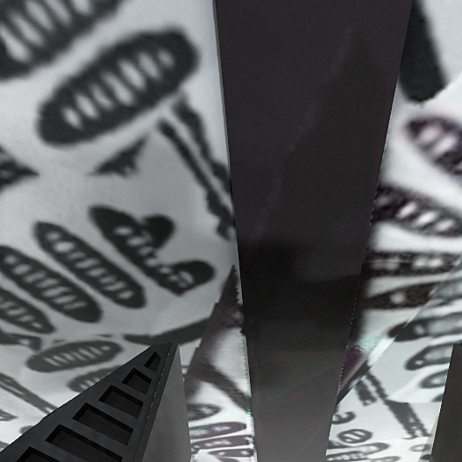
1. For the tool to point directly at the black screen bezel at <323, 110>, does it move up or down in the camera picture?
Up from the camera's view.
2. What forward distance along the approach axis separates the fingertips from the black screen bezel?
Roughly 1.3 centimeters.
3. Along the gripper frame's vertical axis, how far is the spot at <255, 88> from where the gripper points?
The gripper's vertical error to the spot at <255, 88>, expressed in its own frame, is 5.3 centimeters up.
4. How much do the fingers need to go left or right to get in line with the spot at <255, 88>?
Roughly 1.0 centimeters to the left.
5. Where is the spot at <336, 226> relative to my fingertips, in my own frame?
Move the gripper 0.5 centimeters to the right, 2.5 centimeters up and 2.3 centimeters forward.
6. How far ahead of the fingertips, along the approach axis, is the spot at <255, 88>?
1.2 centimeters or so.
